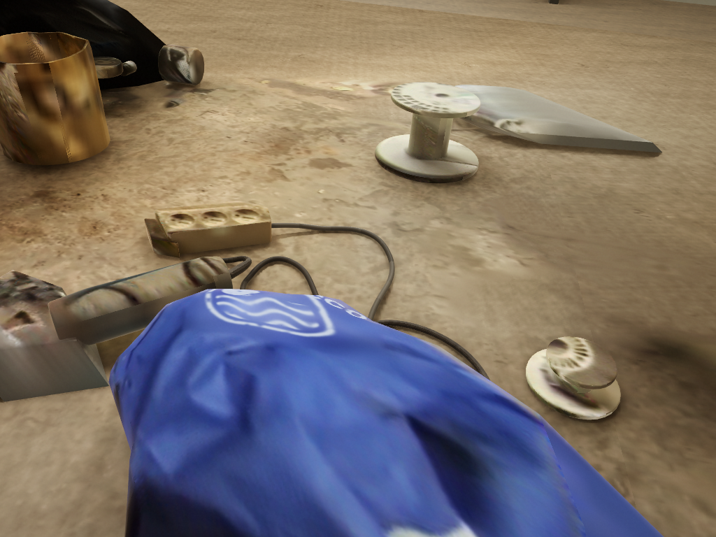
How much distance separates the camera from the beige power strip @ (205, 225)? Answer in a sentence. From the viewpoint of this photo, the beige power strip @ (205, 225) is 77 centimeters away.
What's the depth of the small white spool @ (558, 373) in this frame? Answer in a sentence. The distance between the lens and the small white spool @ (558, 373) is 59 centimeters.
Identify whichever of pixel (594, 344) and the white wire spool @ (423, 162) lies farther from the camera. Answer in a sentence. Of pixel (594, 344) and the white wire spool @ (423, 162), the more remote from the camera is the white wire spool @ (423, 162).
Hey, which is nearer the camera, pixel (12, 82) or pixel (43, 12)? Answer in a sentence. Of the two, pixel (12, 82) and pixel (43, 12), the one nearest the camera is pixel (12, 82).
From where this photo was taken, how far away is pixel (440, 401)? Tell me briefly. Pixel (440, 401) sits 47 centimeters from the camera.
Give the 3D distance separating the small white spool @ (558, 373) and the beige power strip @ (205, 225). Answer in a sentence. The straight-line distance between the small white spool @ (558, 373) and the beige power strip @ (205, 225) is 49 centimeters.
